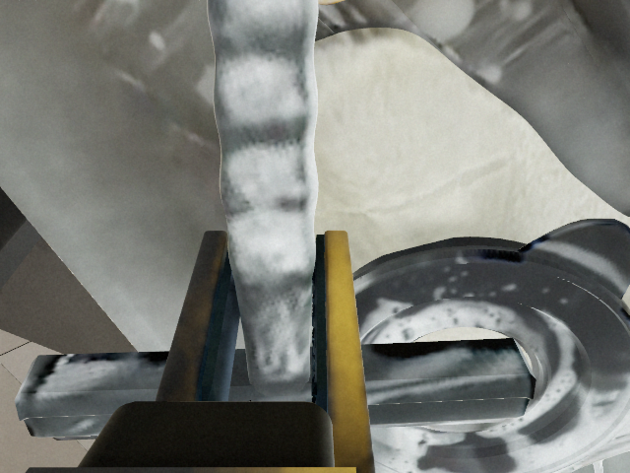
Please tell me the depth of the point at [61, 358] as seen from the camera. Answer: Maybe 18.2 cm.
Does the gap between the lens and the point at [278, 310] exceed 10 cm? Write 1 for yes and 0 for no. Answer: 1
Distance from the point at [61, 358] to the point at [310, 435]? Answer: About 14.2 cm apart.
Calculate the distance from the point at [316, 322] to the point at [42, 419]. Answer: It comes to 9.2 cm.
How far from the camera would you say the point at [497, 149] is? Answer: Close to 21.5 cm.
i need the depth for the point at [310, 435] Answer: About 6.1 cm.
